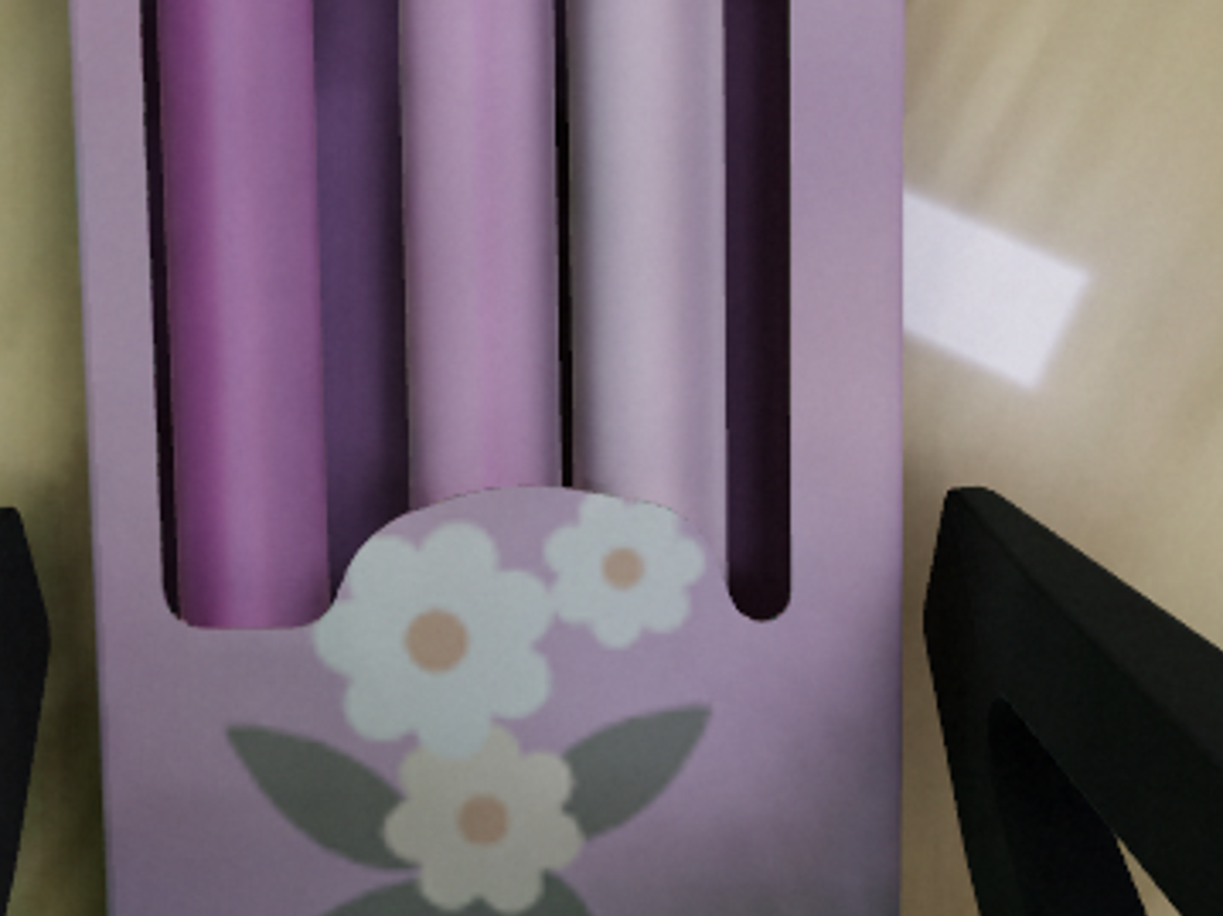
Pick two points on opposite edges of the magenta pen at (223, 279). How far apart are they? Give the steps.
Actual size ~ 1.1 cm
Edges: (167, 281), (320, 276)
Apparent size = sqrt((320 - 167)**2 + (281 - 276)**2) = 153 px
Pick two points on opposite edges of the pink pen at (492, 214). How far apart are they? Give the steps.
Actual size ~ 1.1 cm
Edges: (402, 217), (555, 213)
Apparent size = sqrt((555 - 402)**2 + (217 - 213)**2) = 153 px
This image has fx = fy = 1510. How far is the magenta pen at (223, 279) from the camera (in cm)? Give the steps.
Distance = focal length * actual size / apparent size = 1510 * 1.1 / 153 = 10.9 cm
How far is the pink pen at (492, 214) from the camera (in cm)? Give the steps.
Distance = focal length * actual size / apparent size = 1510 * 1.1 / 153 = 10.9 cm
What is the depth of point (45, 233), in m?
0.12
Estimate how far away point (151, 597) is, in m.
0.11
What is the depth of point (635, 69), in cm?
10.4
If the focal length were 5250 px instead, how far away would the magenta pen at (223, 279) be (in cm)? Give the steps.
Distance = focal length * actual size / apparent size = 5250 * 1.1 / 153 = 37.7 cm
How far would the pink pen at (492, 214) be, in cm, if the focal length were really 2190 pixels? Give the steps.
Distance = focal length * actual size / apparent size = 2190 * 1.1 / 153 = 15.7 cm
